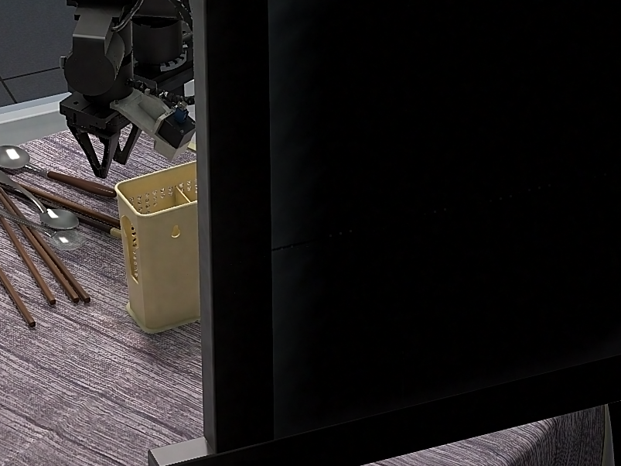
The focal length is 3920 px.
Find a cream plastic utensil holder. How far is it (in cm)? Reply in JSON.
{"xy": [169, 262], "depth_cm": 417.9}
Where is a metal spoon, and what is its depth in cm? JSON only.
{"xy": [18, 158], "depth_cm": 451.2}
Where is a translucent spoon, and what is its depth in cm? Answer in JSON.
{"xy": [61, 238], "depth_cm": 437.3}
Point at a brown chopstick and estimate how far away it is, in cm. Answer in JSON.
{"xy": [80, 292], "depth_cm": 427.9}
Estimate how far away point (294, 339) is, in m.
2.993
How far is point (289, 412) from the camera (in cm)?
303.1
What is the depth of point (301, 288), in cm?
296.9
